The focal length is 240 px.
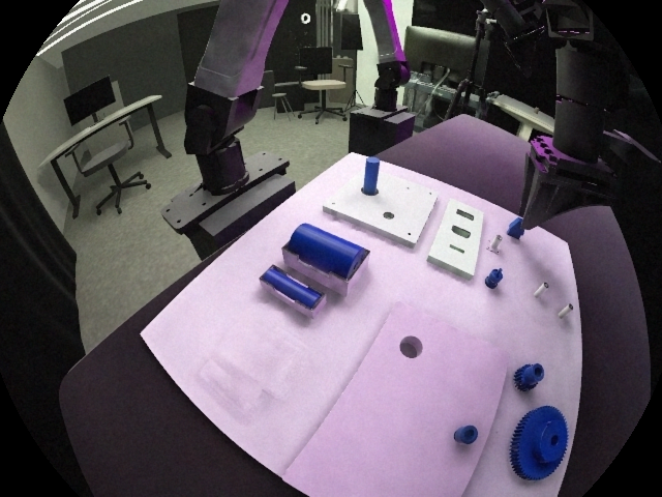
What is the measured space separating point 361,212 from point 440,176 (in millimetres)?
185

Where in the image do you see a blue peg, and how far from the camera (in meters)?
(370, 179), 0.267 meters

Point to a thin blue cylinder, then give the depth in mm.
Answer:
[282, 288], 187 mm

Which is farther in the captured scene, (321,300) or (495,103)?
(495,103)

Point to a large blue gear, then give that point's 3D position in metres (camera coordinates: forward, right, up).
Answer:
[529,437], at (0.095, 0.143, -0.136)

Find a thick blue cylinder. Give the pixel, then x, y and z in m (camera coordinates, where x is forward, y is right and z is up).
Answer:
[337,256], at (0.187, 0.005, -0.006)

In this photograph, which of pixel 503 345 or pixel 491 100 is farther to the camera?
pixel 491 100

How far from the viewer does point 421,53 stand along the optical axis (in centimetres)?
121.7

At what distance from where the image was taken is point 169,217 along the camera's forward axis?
262 mm

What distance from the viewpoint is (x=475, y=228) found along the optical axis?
0.805 ft

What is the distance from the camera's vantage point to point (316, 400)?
140mm

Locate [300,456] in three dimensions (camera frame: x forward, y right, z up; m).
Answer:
(0.104, -0.018, -0.120)

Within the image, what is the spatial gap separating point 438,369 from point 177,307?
0.712ft

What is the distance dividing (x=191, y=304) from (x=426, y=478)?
0.221m

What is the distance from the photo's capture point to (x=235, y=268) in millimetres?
216

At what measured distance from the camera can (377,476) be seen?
0.094 m

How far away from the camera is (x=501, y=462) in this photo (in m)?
0.094

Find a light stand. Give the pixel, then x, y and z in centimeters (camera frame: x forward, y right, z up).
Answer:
(480,28), at (54.9, 59.5, 87.4)

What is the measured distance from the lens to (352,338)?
0.172m

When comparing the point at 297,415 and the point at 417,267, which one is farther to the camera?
the point at 417,267

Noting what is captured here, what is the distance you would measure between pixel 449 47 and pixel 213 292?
1.826 meters

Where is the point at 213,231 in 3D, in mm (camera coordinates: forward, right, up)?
(262, -138, 20)

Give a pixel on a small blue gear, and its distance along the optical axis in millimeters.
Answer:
[522,381], 127 millimeters
